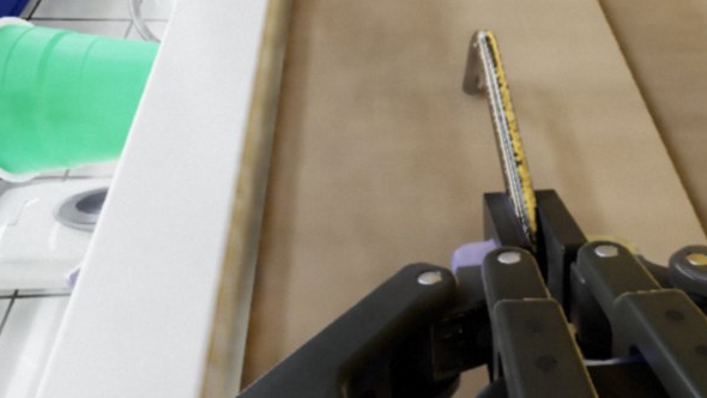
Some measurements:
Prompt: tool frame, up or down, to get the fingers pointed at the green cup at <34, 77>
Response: up

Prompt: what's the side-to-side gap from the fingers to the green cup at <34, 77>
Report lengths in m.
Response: left: 0.222

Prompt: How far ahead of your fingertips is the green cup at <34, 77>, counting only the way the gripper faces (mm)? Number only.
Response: 138

